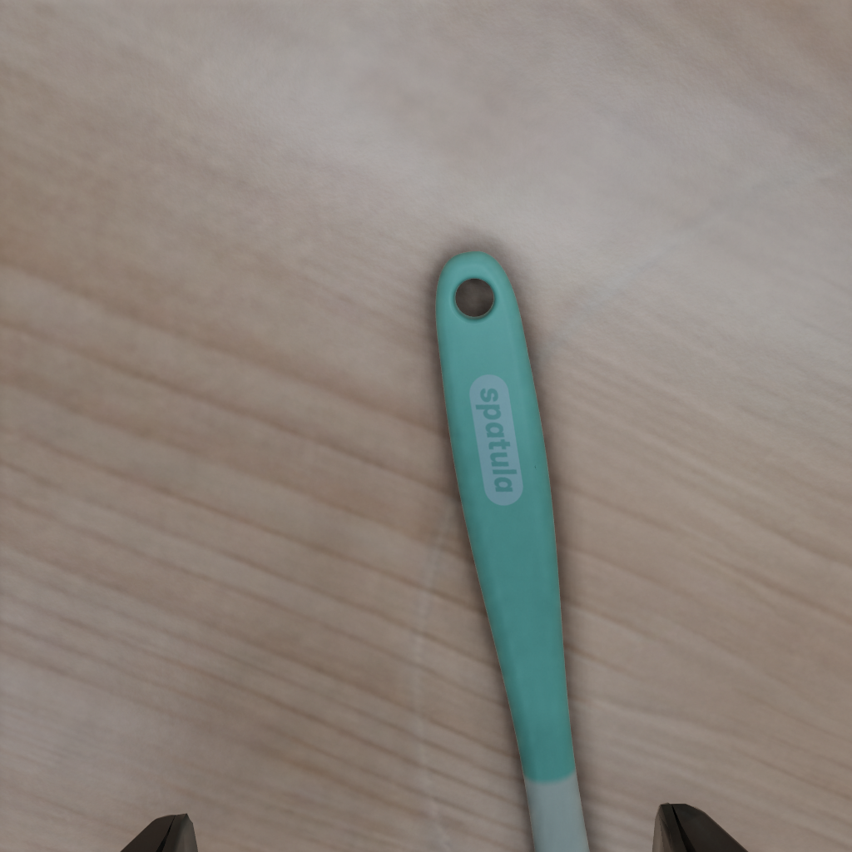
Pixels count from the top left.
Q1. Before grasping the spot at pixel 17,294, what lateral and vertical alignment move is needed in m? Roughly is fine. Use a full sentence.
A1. You point straight at the spot at pixel 17,294 after moving 0.07 m left and 0.03 m up.

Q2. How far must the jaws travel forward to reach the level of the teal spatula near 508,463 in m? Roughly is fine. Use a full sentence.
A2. The forward offset of the teal spatula near 508,463 from the gripper's fingertips along the approach axis is 0.09 m.

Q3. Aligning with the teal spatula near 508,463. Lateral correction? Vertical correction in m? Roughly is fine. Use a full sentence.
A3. The sideways and vertical offset from the gripper's axis to the teal spatula near 508,463 is 0.02 m right and 0.00 m up.

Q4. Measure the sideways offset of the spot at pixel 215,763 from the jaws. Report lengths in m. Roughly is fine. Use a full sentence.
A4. The lateral move that lines the hand up with the spot at pixel 215,763 is 0.04 m left.

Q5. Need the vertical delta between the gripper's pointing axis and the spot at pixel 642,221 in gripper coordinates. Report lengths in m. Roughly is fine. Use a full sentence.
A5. The vertical component of the spot at pixel 642,221's offset from the gripper axis, in the wrist image, is 0.04 m up.

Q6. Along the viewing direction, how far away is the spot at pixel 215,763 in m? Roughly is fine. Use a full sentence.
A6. The range from the camera to the spot at pixel 215,763 is 0.20 m.

